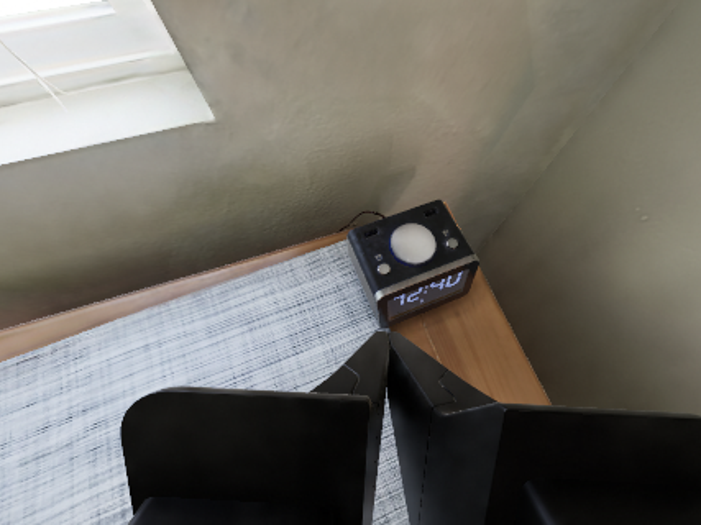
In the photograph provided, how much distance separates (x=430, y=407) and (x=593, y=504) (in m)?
0.027

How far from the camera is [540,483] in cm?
3.3

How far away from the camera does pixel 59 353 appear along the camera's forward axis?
0.292m

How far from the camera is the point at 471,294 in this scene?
0.298 m

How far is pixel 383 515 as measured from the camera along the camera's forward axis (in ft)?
0.752

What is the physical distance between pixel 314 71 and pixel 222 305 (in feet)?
0.769

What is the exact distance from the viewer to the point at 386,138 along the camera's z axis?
1.092ft

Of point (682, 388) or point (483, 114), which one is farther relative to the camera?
point (682, 388)

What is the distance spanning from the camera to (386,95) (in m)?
0.284

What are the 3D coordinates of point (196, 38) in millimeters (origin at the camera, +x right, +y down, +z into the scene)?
(-104, -154, 206)

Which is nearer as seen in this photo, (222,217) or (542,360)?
(222,217)

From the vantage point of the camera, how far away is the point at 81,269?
15.38 inches

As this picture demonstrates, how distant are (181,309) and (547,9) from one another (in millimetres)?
442

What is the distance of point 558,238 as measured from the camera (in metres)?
0.507

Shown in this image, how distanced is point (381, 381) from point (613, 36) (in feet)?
1.445

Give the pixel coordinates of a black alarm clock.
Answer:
(409, 276)

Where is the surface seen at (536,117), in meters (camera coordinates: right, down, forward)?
(0.244, -0.191, 0.370)
